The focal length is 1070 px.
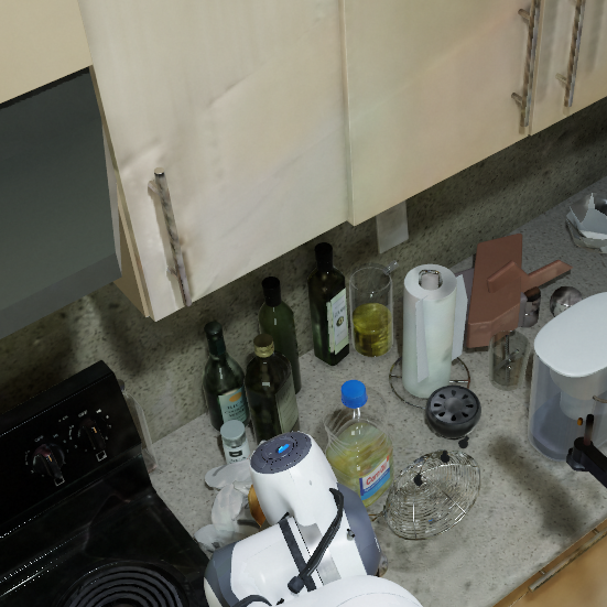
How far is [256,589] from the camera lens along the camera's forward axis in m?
1.040

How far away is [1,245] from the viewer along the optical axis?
101.3 centimetres

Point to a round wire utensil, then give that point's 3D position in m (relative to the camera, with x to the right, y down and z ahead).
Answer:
[402, 472], at (0.142, 0.242, 1.533)

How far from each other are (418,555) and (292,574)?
726 mm

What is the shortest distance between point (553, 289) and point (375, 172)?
2.820 feet

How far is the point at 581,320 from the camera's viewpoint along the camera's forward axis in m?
1.740

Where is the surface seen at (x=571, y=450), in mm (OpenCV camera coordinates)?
(324, 177, 1292)

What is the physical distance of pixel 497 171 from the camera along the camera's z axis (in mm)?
2114

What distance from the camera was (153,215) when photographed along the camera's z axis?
1227 millimetres

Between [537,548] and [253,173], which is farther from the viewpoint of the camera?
[537,548]

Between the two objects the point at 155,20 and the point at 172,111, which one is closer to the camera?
the point at 155,20

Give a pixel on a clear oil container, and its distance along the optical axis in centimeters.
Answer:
(367,299), 193.1 centimeters

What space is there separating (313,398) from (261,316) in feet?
0.720

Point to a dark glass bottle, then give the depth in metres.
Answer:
[264,386], 1.769 metres

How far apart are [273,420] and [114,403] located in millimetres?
308

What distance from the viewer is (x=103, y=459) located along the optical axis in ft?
5.437

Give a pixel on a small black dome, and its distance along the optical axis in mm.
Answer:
[457,421], 1847 mm

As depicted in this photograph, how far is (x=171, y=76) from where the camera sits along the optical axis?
3.715 feet

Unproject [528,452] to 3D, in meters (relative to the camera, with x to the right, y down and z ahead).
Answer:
(0.392, 0.260, 1.864)

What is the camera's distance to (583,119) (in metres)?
2.198
